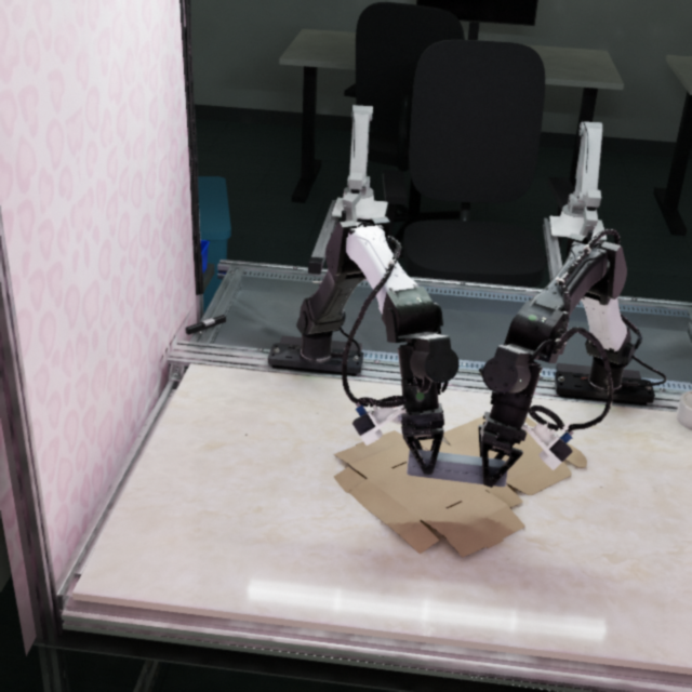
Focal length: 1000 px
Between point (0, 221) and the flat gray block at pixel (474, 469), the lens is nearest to point (0, 221).
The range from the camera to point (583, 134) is 2.6m.
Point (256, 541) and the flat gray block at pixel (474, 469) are 0.4m apart.
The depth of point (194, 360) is 2.1m.
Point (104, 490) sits 1.8m from the camera.
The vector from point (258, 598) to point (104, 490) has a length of 0.5m.
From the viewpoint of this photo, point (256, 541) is 1.6m away.
